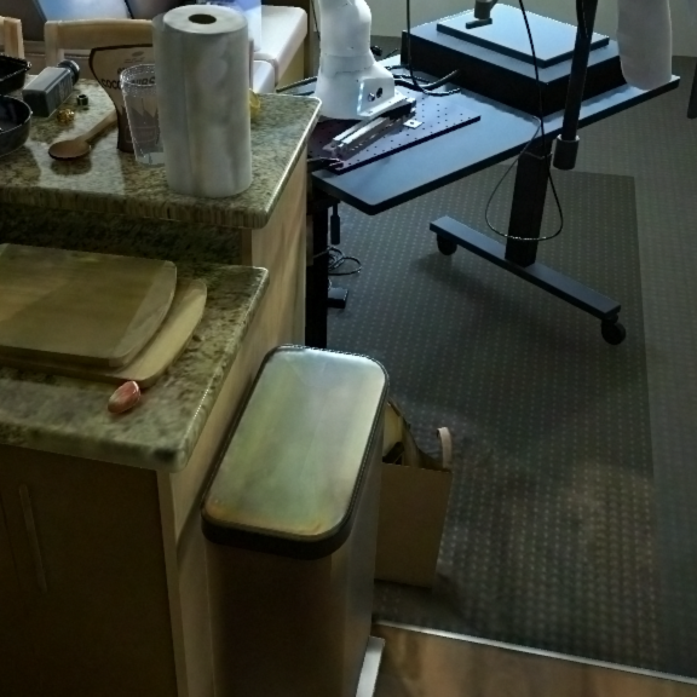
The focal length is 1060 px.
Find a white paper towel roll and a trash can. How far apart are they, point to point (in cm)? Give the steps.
White paper towel roll: pixel (220, 153), depth ≈ 172.4 cm
Trash can: pixel (286, 468), depth ≈ 166.2 cm
Gap in the image plane ≈ 51.5 cm
Depth gap = 172.4 − 166.2 = 6.2 cm
Distance = √(gap in the image plane² + depth gap²) = √(51.5² + 6.2²) = 51.9 cm
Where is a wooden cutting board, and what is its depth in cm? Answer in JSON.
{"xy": [64, 309], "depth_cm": 166.6}
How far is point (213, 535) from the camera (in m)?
1.588
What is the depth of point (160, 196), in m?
1.786
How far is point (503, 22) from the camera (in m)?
2.776
